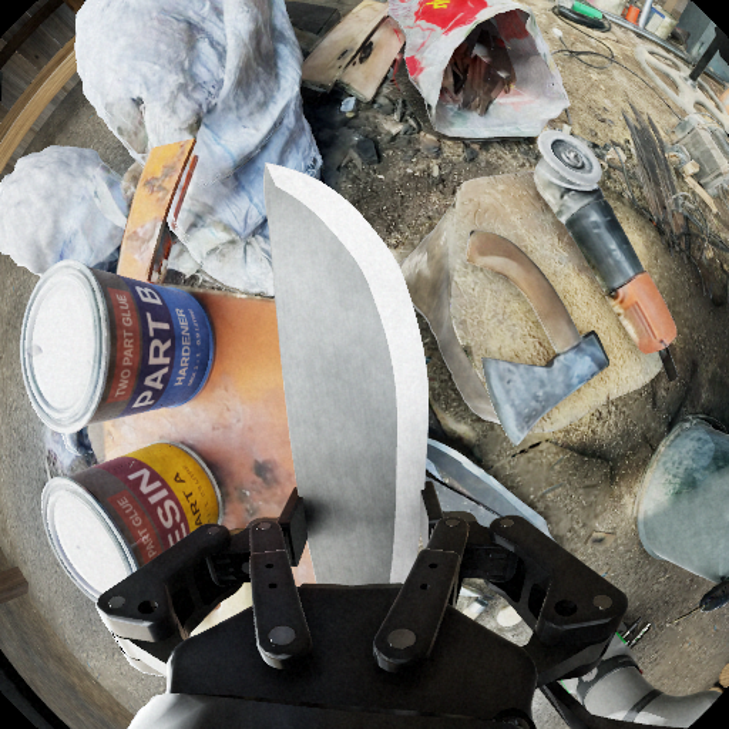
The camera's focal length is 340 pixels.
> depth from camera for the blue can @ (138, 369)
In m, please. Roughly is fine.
0.16 metres
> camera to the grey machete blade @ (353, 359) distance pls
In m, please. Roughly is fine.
0.13 metres
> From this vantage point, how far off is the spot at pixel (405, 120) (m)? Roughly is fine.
0.55 metres
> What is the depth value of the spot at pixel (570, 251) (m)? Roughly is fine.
0.33 metres
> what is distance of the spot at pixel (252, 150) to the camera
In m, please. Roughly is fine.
0.34 metres
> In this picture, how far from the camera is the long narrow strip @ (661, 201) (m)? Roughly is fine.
0.46 metres
